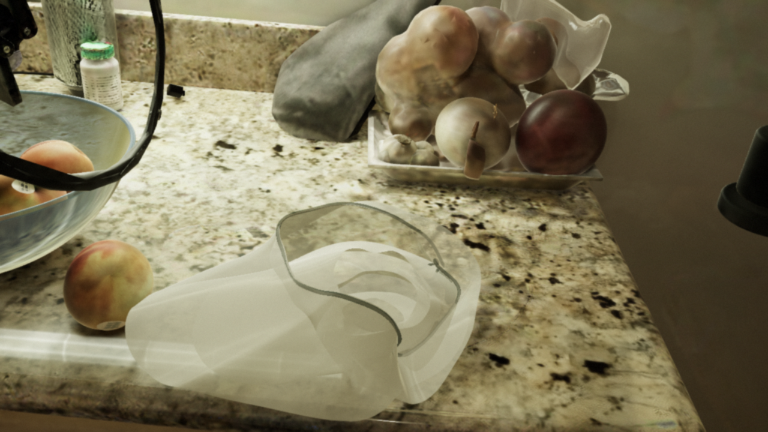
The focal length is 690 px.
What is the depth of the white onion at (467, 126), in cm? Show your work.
Real span ≈ 8.8 cm
Edges: (448, 104), (498, 162)
Apparent span = √((498 − 448)² + (162 − 104)²) = 77 px
Depth = focal length × real span / apparent span = 690 × 8.8 / 77 = 78.9 cm
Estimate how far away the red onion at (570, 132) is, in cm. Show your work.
Real span ≈ 10.4 cm
Edges: (515, 132), (607, 132)
Apparent span = 607 − 515 = 92 px
Depth = focal length × real span / apparent span = 690 × 10.4 / 92 = 78.0 cm
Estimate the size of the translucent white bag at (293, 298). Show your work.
Real span ≈ 22.4 cm
Edges: (190, 277), (470, 336)
Apparent span = √((470 − 190)² + (336 − 277)²) = 286 px
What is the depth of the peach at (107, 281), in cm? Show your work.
Real span ≈ 6.9 cm
Edges: (75, 320), (136, 247)
Apparent span = √((136 − 75)² + (320 − 247)²) = 95 px
Depth = focal length × real span / apparent span = 690 × 6.9 / 95 = 50.1 cm
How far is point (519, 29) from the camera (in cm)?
83.0
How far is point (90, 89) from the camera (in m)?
0.906
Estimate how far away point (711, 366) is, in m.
1.289
